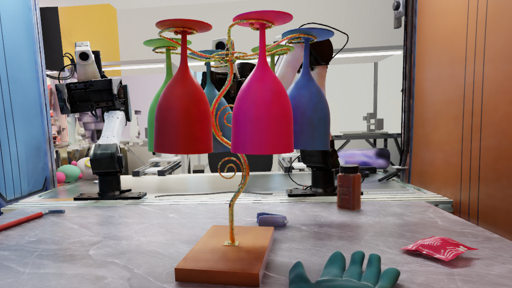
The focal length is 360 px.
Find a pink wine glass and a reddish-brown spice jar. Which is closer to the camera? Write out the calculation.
Pink wine glass: at (265, 114), depth ≈ 43.1 cm
Reddish-brown spice jar: at (346, 200), depth ≈ 84.8 cm
Depths: 43.1 < 84.8
Closer to the camera: pink wine glass
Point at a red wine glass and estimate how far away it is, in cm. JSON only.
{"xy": [172, 132], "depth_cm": 46.1}
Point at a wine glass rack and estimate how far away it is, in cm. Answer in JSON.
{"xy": [230, 253], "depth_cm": 55.1}
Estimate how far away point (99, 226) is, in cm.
80.6
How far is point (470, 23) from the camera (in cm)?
83.6
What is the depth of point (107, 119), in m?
1.147
